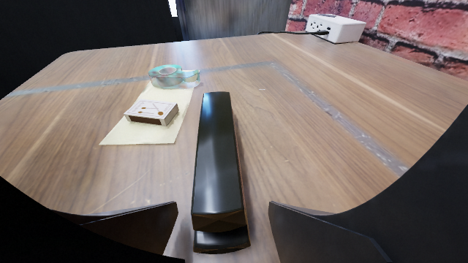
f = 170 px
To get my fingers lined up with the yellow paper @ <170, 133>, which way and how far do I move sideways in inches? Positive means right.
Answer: -2.6
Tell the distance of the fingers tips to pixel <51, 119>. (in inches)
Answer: 10.5
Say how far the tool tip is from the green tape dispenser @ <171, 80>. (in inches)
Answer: 8.6
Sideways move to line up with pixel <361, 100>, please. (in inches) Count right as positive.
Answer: 7.5
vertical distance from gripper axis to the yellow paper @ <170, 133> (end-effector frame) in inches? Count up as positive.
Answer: 0.5
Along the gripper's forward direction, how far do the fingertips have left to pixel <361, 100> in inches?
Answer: 6.1
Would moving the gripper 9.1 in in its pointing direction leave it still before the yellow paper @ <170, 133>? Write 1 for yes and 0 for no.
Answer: 0
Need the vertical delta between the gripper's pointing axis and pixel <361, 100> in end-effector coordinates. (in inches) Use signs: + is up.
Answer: 1.4
